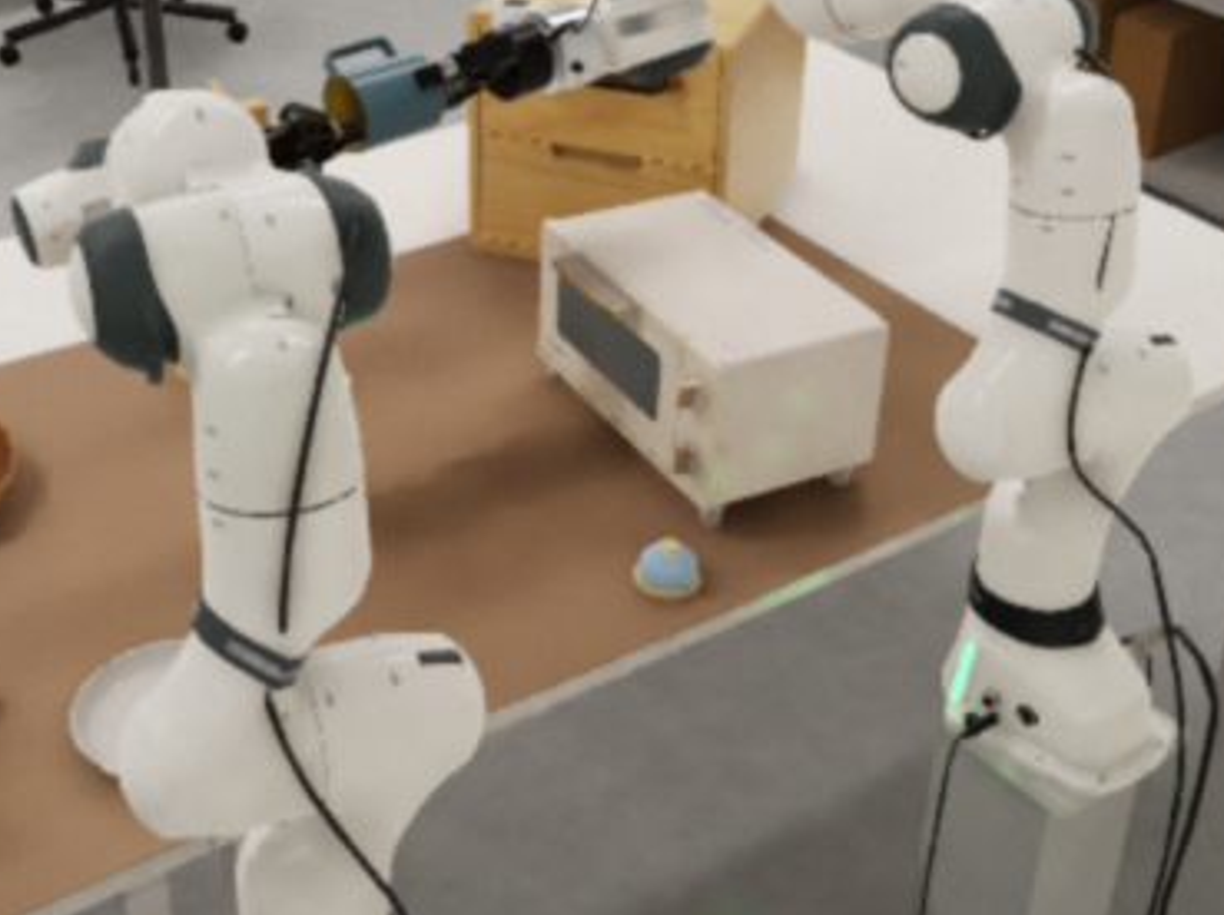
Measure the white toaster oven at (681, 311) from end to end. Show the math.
Physical size ≈ 40.9 cm
Edge pixels: (581, 215), (849, 471)
Apparent size = √((849 − 581)² + (471 − 215)²) = 371 px
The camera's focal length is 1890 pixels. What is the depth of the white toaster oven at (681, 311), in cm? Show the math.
Depth = focal length × physical size ÷ apparent size = 1890 × 40.9 ÷ 371 = 208.4 cm
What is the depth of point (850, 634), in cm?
292.6
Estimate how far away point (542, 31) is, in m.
1.918
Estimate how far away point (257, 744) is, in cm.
124.3
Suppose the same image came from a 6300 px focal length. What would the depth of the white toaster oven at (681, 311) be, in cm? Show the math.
Depth = focal length × physical size ÷ apparent size = 6300 × 40.9 ÷ 371 = 694.5 cm
